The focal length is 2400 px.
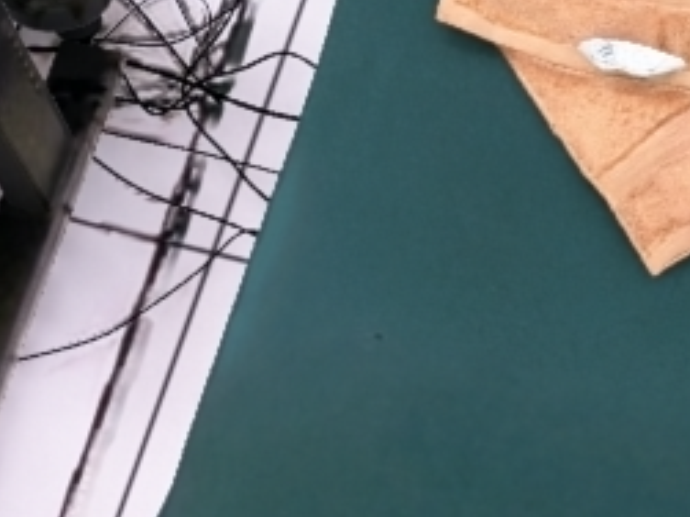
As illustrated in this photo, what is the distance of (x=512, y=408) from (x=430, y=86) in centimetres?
26.8

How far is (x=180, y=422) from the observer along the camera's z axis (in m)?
2.516

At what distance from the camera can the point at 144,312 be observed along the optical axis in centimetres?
256.7

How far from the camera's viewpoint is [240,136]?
8.680ft

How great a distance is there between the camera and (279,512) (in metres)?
1.688

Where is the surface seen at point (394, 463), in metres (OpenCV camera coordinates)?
(0.035, 0.145, 1.691)

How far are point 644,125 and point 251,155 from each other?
944 millimetres

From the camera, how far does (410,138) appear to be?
179.5cm

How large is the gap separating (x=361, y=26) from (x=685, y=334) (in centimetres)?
35.5

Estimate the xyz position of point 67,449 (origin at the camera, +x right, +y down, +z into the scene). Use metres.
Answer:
(-0.291, 0.201, 2.521)

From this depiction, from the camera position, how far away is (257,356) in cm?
174.0

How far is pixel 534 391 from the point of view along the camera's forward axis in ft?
5.573

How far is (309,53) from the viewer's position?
2676 mm

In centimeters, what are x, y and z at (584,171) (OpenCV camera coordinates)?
(17.4, -6.3, 174.9)

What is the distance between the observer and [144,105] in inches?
104.88

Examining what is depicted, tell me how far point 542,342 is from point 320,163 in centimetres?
22.3
